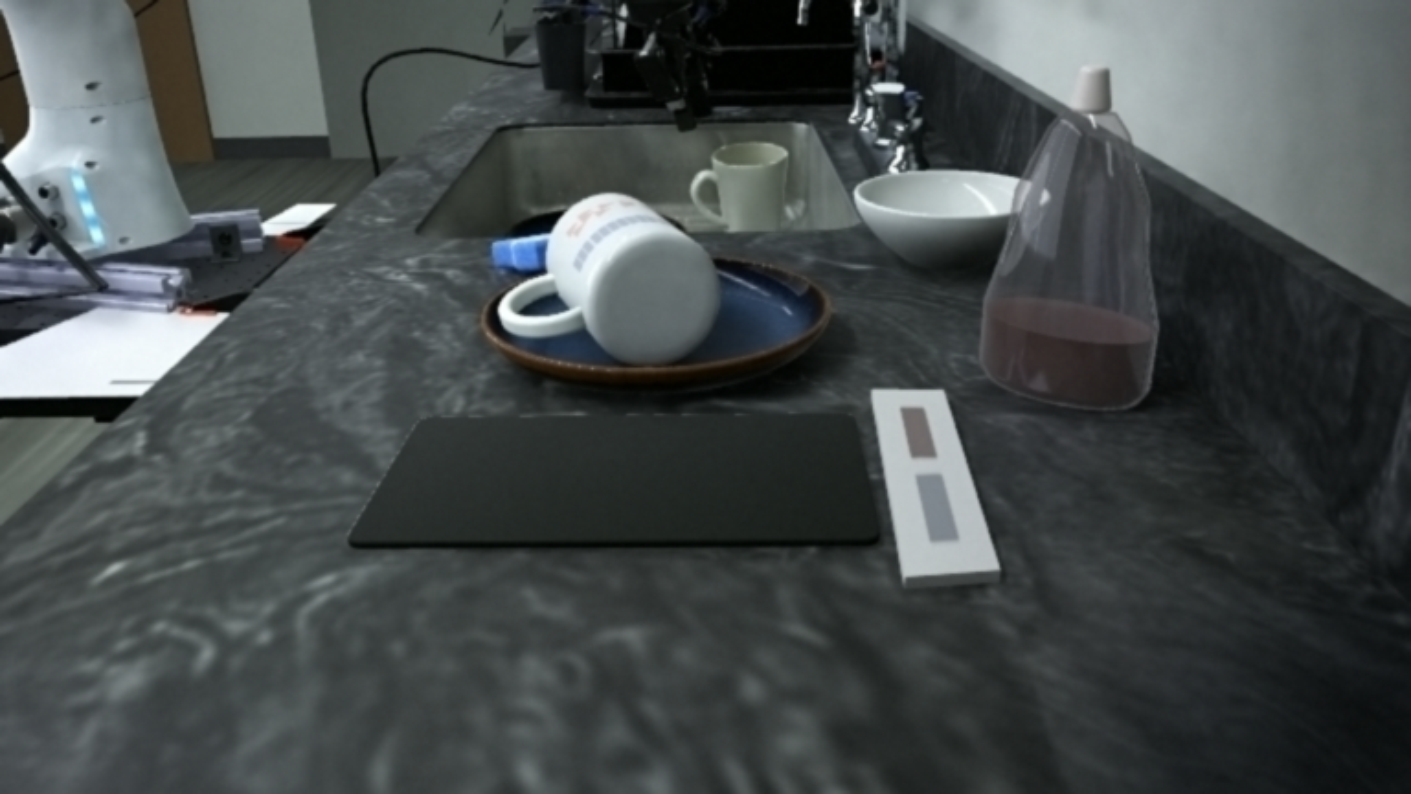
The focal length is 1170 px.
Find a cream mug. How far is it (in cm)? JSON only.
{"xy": [763, 193], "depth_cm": 138.0}
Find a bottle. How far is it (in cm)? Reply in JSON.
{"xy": [1042, 307], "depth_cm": 63.2}
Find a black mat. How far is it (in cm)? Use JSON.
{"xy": [750, 473], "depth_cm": 57.0}
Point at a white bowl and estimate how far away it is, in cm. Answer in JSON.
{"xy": [930, 228], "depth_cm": 82.4}
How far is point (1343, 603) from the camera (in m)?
0.466
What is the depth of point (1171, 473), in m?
0.571
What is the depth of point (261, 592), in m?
0.489
